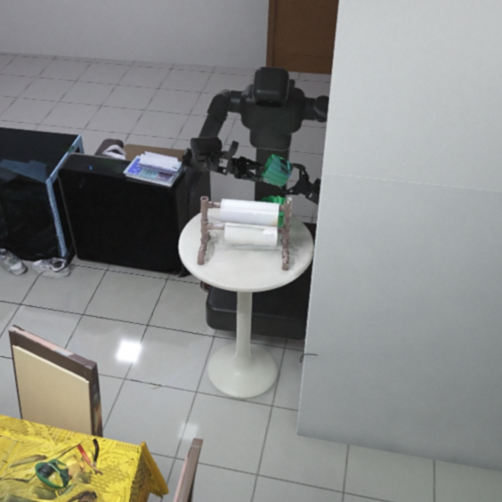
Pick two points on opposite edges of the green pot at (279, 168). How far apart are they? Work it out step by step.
Actual span ≈ 12.5 cm
Edge pixels: (270, 184), (283, 158)
Span in pixels = √((283 − 270)² + (184 − 158)²) = 29 px
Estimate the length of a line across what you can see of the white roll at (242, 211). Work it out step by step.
Actual span ≈ 24.1 cm
Edge pixels: (220, 210), (278, 215)
Span in pixels = √((278 − 220)² + (215 − 210)²) = 58 px
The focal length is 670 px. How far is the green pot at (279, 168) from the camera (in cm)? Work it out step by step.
Depth = focal length × actual span / span in pixels = 670 × 12.5 / 29 = 288.8 cm
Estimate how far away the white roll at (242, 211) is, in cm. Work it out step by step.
Depth = focal length × actual span / span in pixels = 670 × 24.1 / 58 = 278.4 cm
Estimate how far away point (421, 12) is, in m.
1.882
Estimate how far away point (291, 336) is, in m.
3.635
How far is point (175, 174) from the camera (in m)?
3.753
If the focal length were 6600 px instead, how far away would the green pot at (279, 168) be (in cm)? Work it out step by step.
Depth = focal length × actual span / span in pixels = 6600 × 12.5 / 29 = 2844.8 cm
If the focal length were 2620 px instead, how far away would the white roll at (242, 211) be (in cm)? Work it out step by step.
Depth = focal length × actual span / span in pixels = 2620 × 24.1 / 58 = 1088.7 cm
